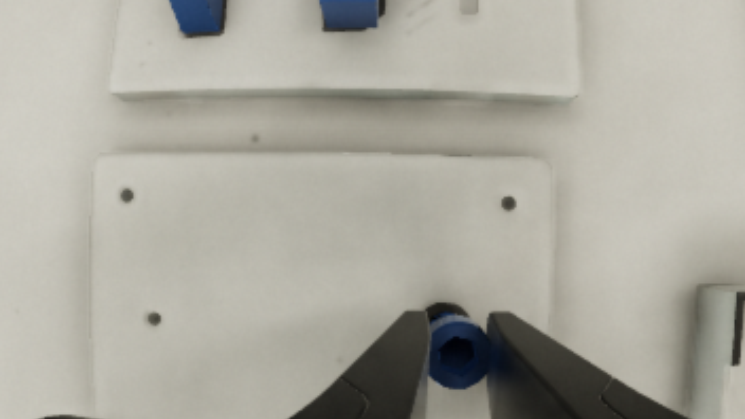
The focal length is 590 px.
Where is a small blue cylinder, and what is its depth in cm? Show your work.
Position in the image: (466, 350)
Endpoints: (458, 389), (461, 315)
Apparent size = √((461 − 458)² + (389 − 315)²) = 74 px
Actual size ≈ 1.4 cm
Depth = focal length × actual size / apparent size = 590 × 1.4 / 74 = 11.2 cm
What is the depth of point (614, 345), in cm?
14.1
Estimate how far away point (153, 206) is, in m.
0.13
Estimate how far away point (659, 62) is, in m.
0.14
